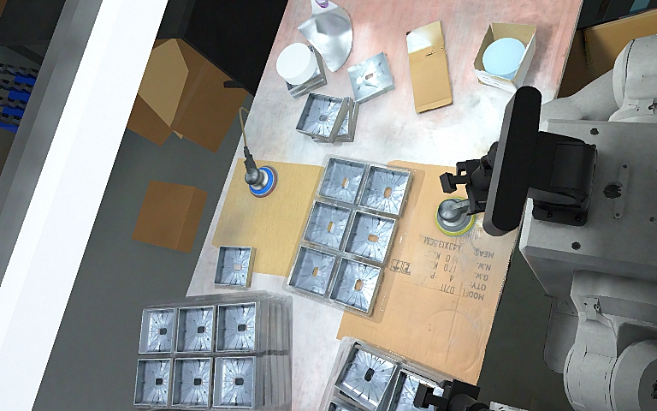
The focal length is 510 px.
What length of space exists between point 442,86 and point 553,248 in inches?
40.07

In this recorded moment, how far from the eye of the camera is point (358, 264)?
151.5 cm

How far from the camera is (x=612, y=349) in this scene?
619mm

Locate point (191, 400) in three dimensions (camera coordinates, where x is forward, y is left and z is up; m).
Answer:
(1.483, 0.399, -0.566)

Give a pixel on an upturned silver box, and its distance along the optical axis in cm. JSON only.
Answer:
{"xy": [362, 93], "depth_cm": 165.5}

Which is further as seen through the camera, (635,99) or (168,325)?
(168,325)

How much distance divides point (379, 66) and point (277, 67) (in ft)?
1.153

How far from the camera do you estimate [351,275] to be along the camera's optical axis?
4.982ft

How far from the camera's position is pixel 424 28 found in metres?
1.633

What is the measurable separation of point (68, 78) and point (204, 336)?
3.615 ft

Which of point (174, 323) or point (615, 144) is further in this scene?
point (174, 323)

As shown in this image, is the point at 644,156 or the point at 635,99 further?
the point at 635,99

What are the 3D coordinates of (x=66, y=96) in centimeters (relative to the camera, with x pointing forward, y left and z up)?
(56.2, 28.9, 12.0)

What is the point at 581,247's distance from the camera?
60.7cm

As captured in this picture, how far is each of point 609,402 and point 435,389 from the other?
0.692m

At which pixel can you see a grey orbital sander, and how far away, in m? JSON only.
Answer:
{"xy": [454, 223], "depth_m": 1.403}

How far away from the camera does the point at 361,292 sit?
1.490 m

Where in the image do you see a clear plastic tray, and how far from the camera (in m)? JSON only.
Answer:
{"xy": [288, 311], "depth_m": 1.578}

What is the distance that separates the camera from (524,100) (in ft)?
1.943

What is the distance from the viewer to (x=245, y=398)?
140.5cm
